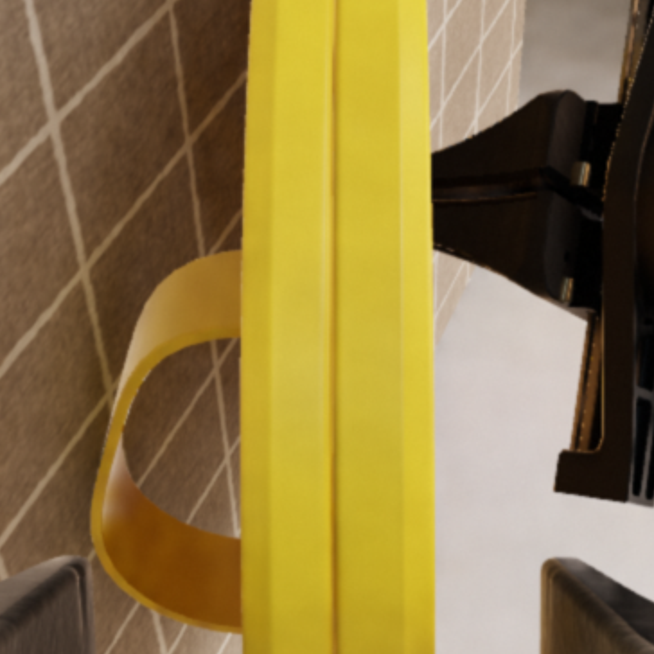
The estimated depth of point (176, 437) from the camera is 14.5in.
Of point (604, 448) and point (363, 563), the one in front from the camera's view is point (363, 563).
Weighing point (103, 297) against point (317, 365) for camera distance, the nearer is point (317, 365).
